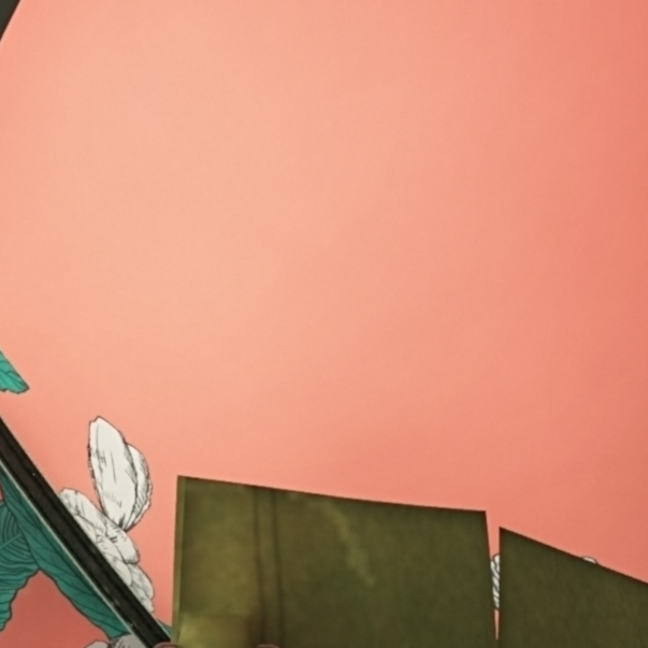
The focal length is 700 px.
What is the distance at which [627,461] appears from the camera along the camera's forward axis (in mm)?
460

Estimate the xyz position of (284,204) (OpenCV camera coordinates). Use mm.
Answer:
(-29, -88, 514)

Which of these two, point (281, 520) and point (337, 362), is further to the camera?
point (337, 362)

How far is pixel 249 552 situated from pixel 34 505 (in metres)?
0.95

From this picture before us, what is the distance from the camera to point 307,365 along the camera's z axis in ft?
1.89

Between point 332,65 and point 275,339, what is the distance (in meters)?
0.23

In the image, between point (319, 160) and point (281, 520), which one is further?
point (319, 160)

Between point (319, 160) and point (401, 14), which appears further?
point (319, 160)

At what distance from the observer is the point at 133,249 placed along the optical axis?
2.042ft

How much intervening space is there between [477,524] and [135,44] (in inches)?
18.93

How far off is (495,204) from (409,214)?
6.2 centimetres

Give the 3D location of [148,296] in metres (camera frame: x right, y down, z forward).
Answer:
(-0.163, -0.026, 0.641)

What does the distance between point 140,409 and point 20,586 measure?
1.291ft

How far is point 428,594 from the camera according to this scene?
139 mm

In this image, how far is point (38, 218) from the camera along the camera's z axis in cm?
67.8

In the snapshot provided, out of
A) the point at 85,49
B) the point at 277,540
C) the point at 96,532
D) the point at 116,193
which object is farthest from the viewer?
the point at 96,532

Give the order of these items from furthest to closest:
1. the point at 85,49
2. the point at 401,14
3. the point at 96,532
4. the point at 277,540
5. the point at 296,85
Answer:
the point at 96,532 > the point at 85,49 > the point at 296,85 > the point at 401,14 > the point at 277,540

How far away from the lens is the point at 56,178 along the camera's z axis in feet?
2.08

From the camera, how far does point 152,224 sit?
1.952ft

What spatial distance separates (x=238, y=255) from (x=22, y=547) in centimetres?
63.0

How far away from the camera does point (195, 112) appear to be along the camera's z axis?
51.5cm

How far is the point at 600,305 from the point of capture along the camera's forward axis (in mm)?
424

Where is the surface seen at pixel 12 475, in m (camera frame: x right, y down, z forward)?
(-0.450, 0.224, 0.938)
